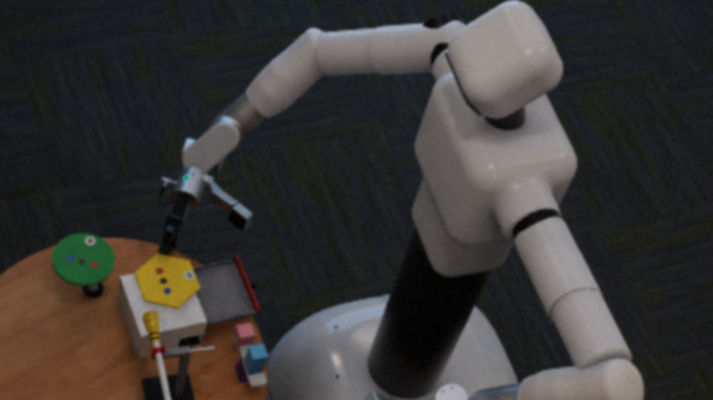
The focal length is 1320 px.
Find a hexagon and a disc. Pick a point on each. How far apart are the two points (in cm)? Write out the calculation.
Hexagon: pixel (156, 281), depth ≈ 252.2 cm
Disc: pixel (81, 266), depth ≈ 252.0 cm
Difference across the image ≈ 14.7 cm
Depth difference = 252.2 - 252.0 = 0.2 cm
Total distance = √(difference across the image² + depth difference²) = √(14.7² + 0.2²) = 14.7 cm
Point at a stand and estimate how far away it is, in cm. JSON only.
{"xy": [185, 391], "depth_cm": 248.4}
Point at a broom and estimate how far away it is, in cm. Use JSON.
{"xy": [150, 322], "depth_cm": 235.3}
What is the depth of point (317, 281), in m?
3.64
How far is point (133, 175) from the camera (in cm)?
375.7
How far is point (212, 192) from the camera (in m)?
2.65
